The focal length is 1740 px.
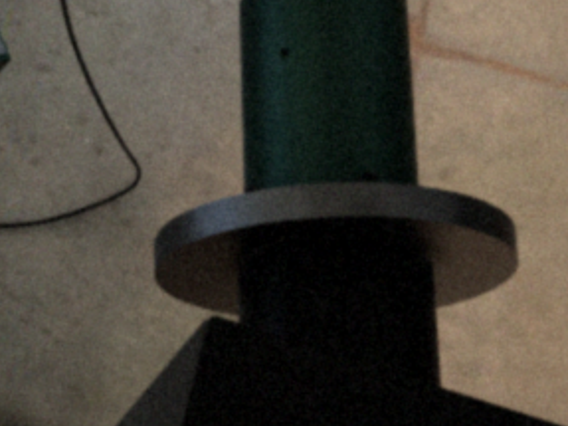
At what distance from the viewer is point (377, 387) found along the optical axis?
691 mm

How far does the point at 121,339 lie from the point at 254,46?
1.693m

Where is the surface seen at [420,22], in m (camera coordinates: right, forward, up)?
(0.218, 2.788, 0.304)

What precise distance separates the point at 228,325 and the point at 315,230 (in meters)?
0.080

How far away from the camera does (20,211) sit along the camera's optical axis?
249.7 cm

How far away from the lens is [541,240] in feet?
8.919

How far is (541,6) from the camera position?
2.862 meters

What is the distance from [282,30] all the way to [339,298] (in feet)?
0.438

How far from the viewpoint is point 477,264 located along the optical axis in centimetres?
79.9

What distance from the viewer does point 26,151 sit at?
253.0 cm

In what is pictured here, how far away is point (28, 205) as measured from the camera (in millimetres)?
2504

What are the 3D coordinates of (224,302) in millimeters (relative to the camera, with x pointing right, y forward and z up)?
(-29, 848, -43)

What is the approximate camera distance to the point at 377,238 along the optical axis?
758mm

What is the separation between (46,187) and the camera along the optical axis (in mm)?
2520

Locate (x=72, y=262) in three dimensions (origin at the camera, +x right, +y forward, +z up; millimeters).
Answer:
(-304, 2494, -71)
